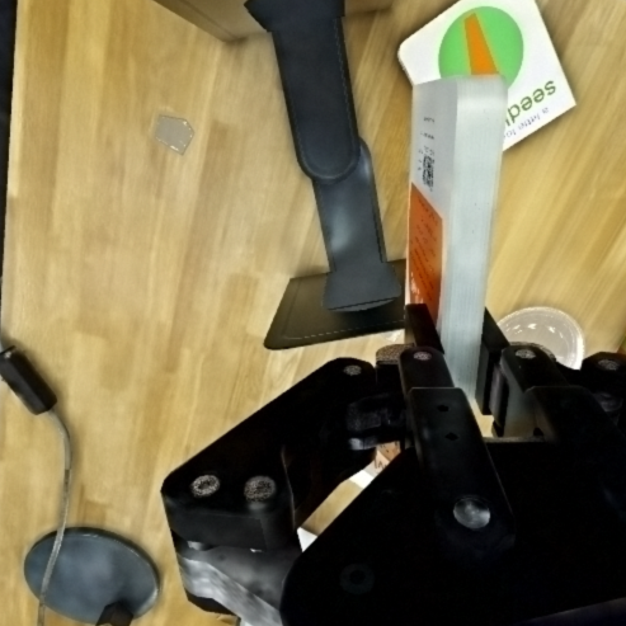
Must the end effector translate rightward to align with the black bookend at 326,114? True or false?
False.
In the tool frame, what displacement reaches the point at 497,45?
6.5 cm to the right, 10.4 cm up and 23.1 cm forward.
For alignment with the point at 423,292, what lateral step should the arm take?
0.7 cm to the left.
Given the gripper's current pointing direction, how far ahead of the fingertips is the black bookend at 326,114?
23.6 cm.
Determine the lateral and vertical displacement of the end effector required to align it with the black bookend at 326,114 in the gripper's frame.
5.1 cm to the left and 6.1 cm up.
